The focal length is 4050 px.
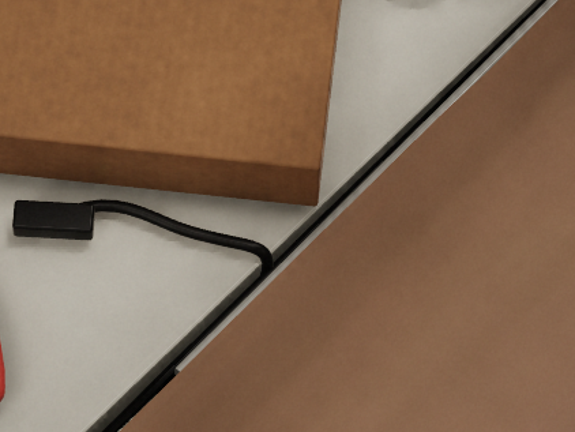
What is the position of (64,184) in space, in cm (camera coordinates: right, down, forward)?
(-11.2, -1.6, 203.4)

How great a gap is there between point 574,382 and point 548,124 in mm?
141

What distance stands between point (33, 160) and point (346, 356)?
0.18 m

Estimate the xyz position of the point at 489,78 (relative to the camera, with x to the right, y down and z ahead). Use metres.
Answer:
(0.103, -0.070, 2.058)

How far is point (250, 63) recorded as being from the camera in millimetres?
2013

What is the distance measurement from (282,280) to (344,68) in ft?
0.41

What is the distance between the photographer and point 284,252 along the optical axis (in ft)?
6.65

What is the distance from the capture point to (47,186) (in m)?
2.03

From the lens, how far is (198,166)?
2.00 metres

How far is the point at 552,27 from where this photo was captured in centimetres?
206.9

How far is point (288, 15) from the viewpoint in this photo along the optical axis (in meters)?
2.02

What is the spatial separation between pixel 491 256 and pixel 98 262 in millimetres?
195

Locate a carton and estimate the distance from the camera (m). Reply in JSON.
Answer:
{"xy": [81, 33], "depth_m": 2.019}

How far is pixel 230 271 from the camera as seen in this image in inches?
79.33

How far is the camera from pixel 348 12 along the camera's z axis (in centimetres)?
207.8
